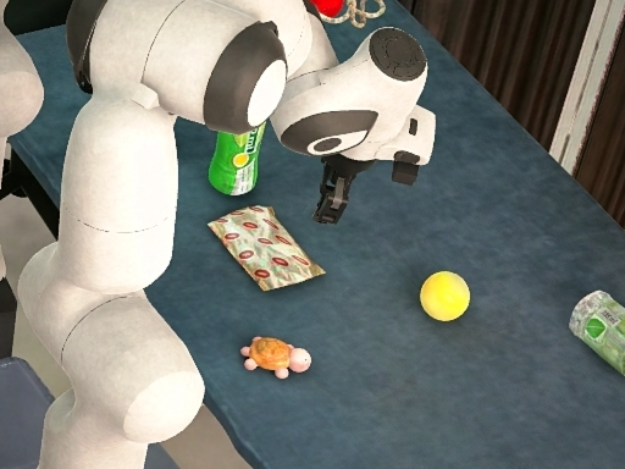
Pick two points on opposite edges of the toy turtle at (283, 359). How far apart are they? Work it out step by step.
Real size: about 8.7 cm
Endpoints: (241, 348), (308, 366)
Size in the image = sqrt((308 - 241)^2 + (366 - 348)^2) = 69 px
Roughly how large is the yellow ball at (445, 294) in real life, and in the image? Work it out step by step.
Real size: about 6.4 cm
Endpoints: (427, 313), (462, 278)
Size in the image = sqrt((462 - 427)^2 + (313 - 278)^2) = 49 px
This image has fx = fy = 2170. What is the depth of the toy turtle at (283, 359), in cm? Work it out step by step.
Distance from the camera = focal length * real size / size in the image = 2170 * 8.7 / 69 = 273.6 cm
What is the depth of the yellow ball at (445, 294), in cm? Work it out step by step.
Distance from the camera = focal length * real size / size in the image = 2170 * 6.4 / 49 = 283.4 cm
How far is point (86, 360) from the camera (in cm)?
213.3
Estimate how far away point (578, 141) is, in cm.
328.9
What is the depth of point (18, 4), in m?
3.651
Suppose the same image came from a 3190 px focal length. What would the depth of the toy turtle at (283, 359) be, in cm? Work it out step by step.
Distance from the camera = focal length * real size / size in the image = 3190 * 8.7 / 69 = 402.2 cm
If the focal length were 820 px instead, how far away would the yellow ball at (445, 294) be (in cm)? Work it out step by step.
Distance from the camera = focal length * real size / size in the image = 820 * 6.4 / 49 = 107.1 cm
